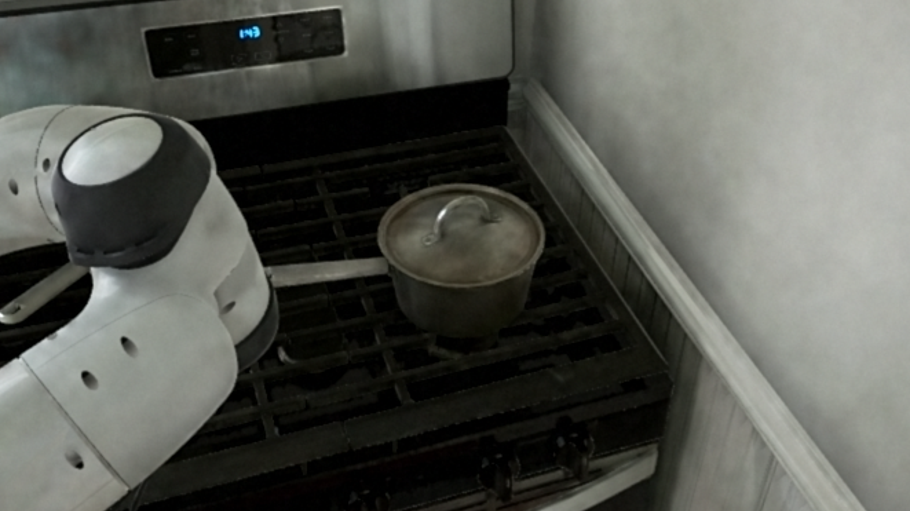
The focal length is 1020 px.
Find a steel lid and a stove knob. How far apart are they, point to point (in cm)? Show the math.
Steel lid: pixel (483, 240), depth ≈ 117.0 cm
Stove knob: pixel (570, 456), depth ≈ 120.2 cm
Difference in the image plane ≈ 27.2 cm
Depth difference = 120.2 - 117.0 = 3.2 cm
Total distance = √(difference in the image plane² + depth difference²) = √(27.2² + 3.2²) = 27.4 cm
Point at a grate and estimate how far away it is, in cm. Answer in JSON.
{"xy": [437, 418], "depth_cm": 110.4}
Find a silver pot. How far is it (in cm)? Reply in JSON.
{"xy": [437, 305], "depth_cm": 115.2}
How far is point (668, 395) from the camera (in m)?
1.228
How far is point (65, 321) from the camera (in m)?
1.182
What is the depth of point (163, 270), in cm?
66.9
